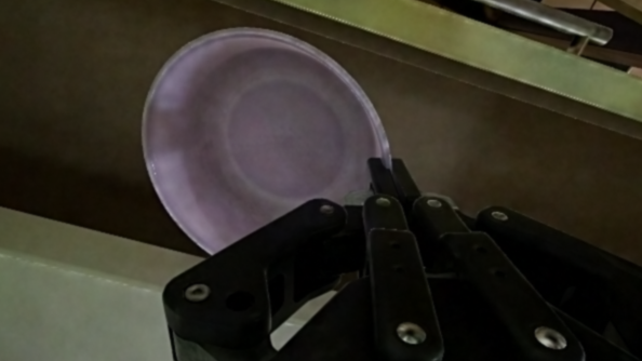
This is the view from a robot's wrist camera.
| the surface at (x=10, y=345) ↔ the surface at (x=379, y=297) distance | 22.3 cm |
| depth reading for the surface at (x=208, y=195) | 21.4 cm |
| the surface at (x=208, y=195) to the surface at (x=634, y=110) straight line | 22.1 cm |
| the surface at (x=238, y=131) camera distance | 20.9 cm |
